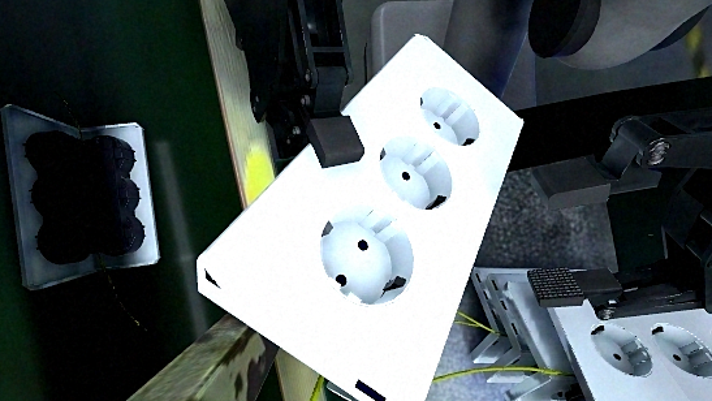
Which object has the greater depth, pixel (172, 306) or pixel (42, 257)?
Answer:
Pixel (172, 306)
How far off is pixel (147, 65) from whoever took this picture?
Answer:
37.6 cm
If you stretched a string from pixel (520, 9) straight to pixel (216, 383), how long would it be?
Answer:
75.4 cm
Is the camera closer to pixel (591, 17) than to pixel (216, 383)?
Answer:
No
